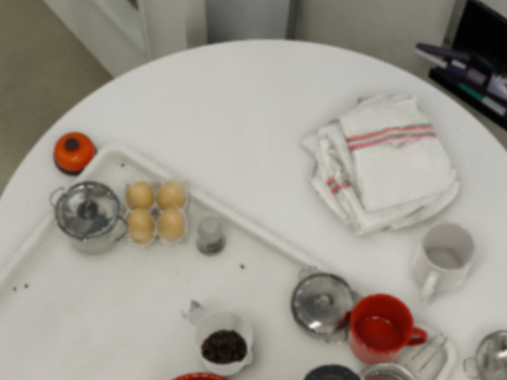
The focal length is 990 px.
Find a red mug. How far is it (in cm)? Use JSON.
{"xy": [390, 327], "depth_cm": 149.0}
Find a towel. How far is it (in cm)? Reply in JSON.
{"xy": [402, 161], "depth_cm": 152.7}
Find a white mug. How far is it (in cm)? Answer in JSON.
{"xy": [442, 242], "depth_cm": 152.6}
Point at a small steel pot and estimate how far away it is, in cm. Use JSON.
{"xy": [325, 336], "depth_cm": 145.2}
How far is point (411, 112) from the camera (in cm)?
158.1
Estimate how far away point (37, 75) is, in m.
2.531
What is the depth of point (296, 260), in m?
1.522
